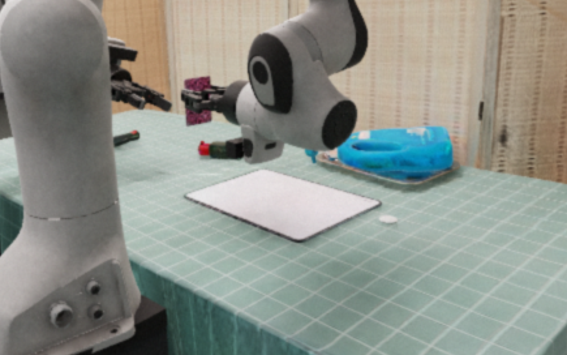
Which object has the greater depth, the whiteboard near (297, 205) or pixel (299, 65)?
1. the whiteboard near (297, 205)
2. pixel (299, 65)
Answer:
1.
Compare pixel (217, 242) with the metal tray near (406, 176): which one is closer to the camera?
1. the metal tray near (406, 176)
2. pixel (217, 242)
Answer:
2.
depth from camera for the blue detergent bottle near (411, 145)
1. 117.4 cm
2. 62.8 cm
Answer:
1.
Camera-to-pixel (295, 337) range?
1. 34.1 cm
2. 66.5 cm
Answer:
2.
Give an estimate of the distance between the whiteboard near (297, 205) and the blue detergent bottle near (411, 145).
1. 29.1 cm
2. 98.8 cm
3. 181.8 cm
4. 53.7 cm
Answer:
1.
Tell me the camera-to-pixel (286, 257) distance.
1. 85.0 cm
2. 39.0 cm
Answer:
1.
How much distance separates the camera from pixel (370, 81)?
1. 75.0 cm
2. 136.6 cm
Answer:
2.
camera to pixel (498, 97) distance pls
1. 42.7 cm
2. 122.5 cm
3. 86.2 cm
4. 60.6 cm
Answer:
2.
